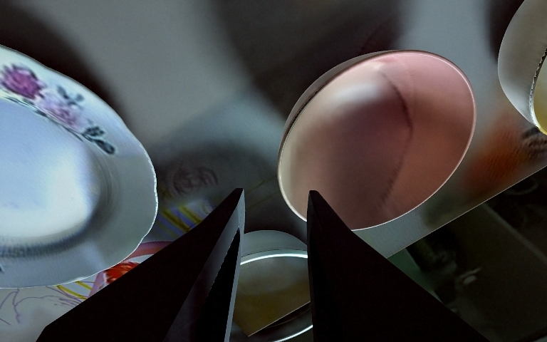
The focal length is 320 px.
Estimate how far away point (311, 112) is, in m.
0.19
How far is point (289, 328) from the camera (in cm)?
27.0
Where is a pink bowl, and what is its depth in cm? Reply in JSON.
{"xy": [422, 107], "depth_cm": 18.7}
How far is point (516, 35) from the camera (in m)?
0.17
